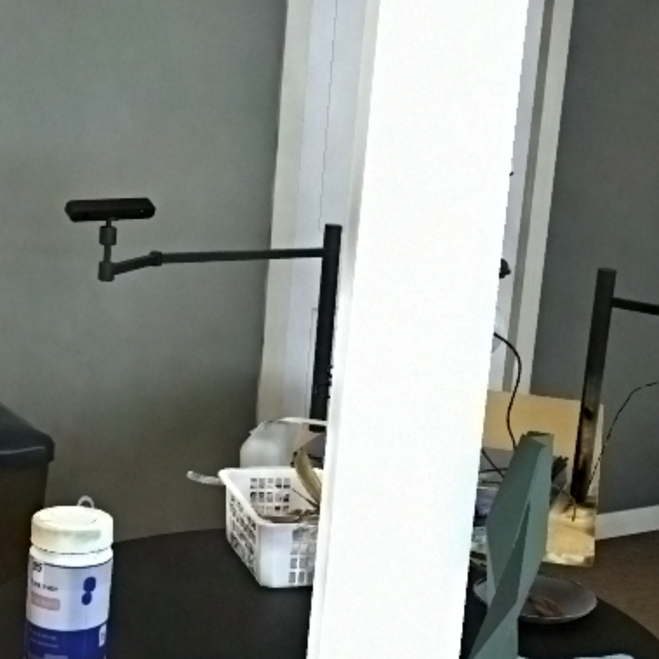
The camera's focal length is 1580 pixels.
estimated depth of the wipes canister at pixel 73,616 (m): 2.1
depth at the spot at 179,432 (m): 4.2
the spot at 595,599/the spot at 171,16 closer to camera: spot at 595,599
the spot at 131,82 depth from viewpoint (m): 3.9
camera depth of the spot at 84,94 (m): 3.9
